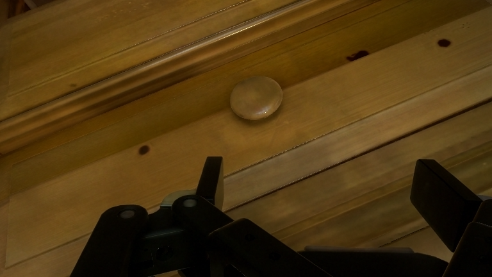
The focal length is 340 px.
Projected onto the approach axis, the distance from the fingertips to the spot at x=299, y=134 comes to 11.6 centimetres.
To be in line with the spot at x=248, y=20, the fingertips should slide 3.7 centimetres left.
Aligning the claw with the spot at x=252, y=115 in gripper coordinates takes 3.1 centimetres left and 1.2 centimetres down.
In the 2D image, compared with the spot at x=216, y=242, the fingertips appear higher.
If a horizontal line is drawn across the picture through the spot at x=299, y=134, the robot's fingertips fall below it.
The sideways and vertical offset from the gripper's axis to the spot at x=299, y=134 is 0.8 centimetres right and 2.7 centimetres down.
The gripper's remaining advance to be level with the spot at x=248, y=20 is 24.1 centimetres.
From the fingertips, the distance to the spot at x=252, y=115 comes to 12.2 centimetres.
